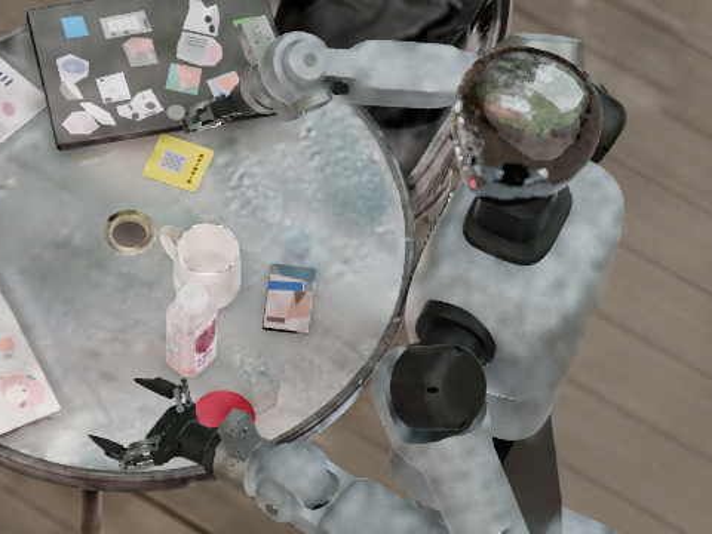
what's the real distance point x=39, y=416 to the juice bottle @ x=184, y=353
Answer in m. A rough figure will do. Answer: 0.2 metres
Checking: how far is the juice bottle @ x=184, y=353 from my camera right now? Answer in m. A rough figure will do. Answer: 4.6 metres
Is the small yellow card @ x=169, y=162 less than 2 metres from the camera? Answer: No
Is the separation between point x=3, y=106 and the camera under 3 metres? Answer: No
Point x=469, y=141 to the white cup @ x=205, y=260, how far? Answer in m. A rough figure will do. Answer: 0.9 metres
From this vantage point, how far off is the round ring @ x=132, y=251? Answer in m. A rough figure will do. Answer: 4.7 metres
